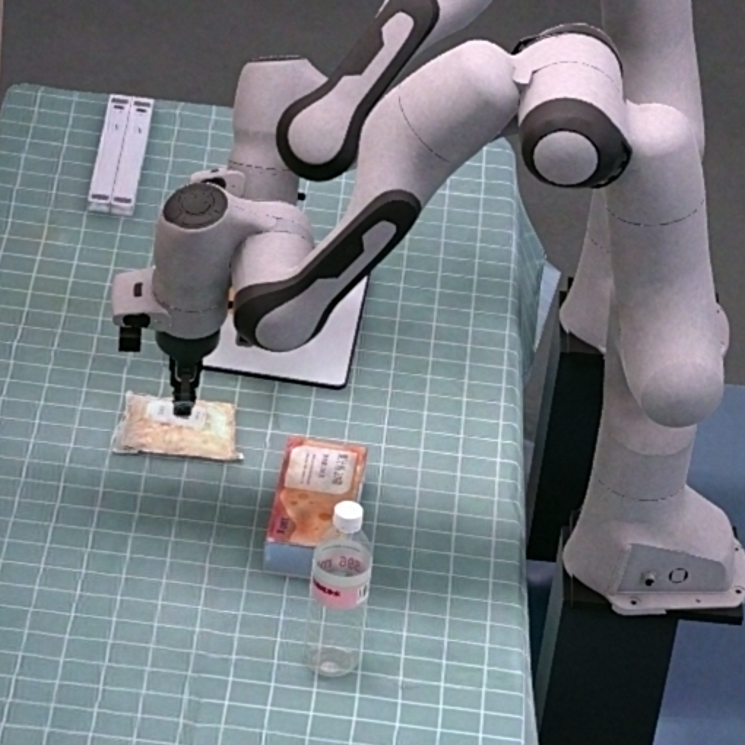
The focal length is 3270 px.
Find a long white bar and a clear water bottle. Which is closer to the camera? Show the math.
Long white bar: at (110, 195), depth: about 434.1 cm
Clear water bottle: at (341, 634), depth: about 363.1 cm
Comparison: 363.1 < 434.1
Answer: clear water bottle
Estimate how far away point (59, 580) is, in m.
3.741
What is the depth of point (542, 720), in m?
3.963
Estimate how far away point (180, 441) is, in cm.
394.5
